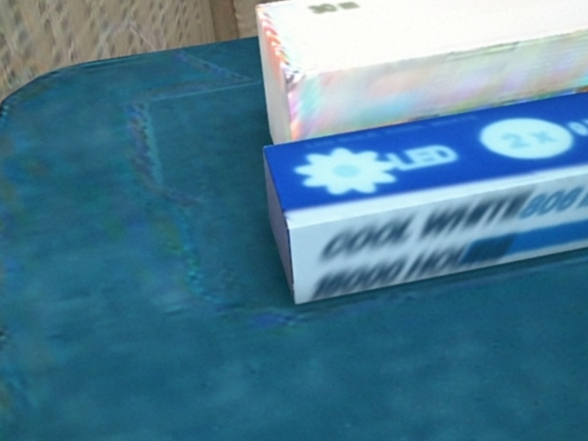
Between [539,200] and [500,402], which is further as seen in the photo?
[539,200]

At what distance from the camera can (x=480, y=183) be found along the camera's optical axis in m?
0.425

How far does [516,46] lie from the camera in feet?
1.496

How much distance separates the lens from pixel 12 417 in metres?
0.400

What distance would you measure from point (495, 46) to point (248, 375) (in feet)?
0.549

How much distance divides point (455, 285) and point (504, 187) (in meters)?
0.045

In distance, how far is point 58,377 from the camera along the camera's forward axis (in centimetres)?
41.5

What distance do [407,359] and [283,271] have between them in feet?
0.234

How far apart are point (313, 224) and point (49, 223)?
0.139 metres

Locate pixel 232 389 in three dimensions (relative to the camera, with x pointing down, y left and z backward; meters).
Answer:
(0.061, 0.022, -0.403)

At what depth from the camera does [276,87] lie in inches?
18.80

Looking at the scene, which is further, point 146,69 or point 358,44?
point 146,69

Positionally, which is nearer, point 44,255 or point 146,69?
point 44,255

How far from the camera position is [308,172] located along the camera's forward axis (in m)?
0.439

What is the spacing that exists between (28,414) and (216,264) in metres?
0.101

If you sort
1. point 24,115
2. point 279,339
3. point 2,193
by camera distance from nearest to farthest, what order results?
point 279,339, point 2,193, point 24,115

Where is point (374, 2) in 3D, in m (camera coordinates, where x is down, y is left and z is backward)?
(-0.096, -0.035, -0.491)

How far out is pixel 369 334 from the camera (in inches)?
16.58

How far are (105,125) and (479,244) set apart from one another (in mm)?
211

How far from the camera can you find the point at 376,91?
0.455 metres

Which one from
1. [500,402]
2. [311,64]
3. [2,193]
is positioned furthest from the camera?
[2,193]

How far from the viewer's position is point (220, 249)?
46.9cm

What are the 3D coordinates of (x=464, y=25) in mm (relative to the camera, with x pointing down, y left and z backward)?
(-82, -72, -468)
